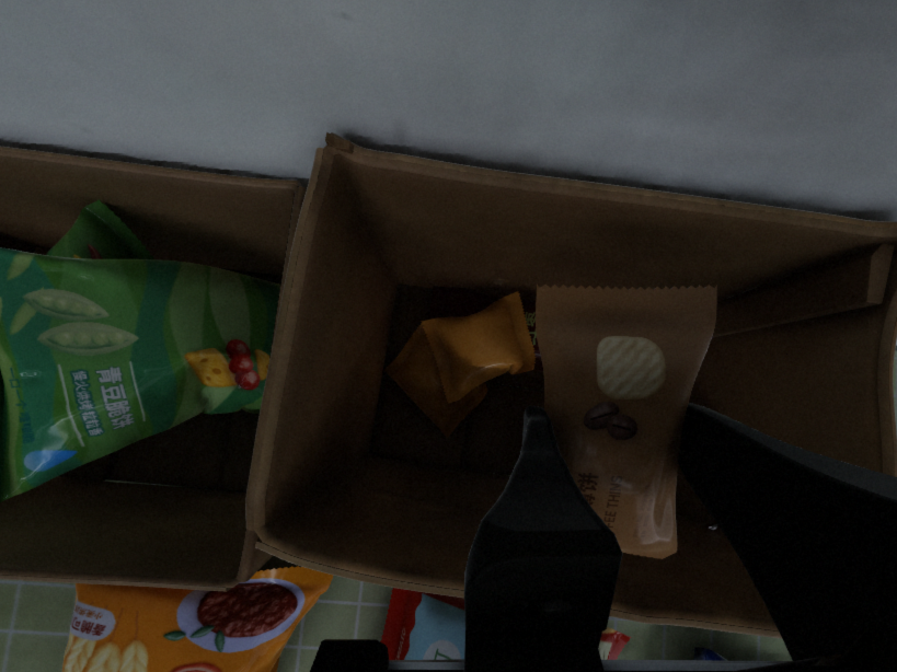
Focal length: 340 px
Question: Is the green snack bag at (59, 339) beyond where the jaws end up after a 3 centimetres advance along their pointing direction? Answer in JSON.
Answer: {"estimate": true}

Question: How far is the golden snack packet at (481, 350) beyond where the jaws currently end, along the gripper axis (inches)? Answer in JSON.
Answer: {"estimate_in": 4.8}

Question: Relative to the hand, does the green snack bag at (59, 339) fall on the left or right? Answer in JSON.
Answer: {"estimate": "left"}

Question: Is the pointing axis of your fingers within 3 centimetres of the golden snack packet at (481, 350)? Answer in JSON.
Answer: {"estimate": false}

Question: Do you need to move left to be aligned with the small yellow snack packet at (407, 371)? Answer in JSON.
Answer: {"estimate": true}

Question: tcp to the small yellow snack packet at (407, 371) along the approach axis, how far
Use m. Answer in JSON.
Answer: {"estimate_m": 0.152}

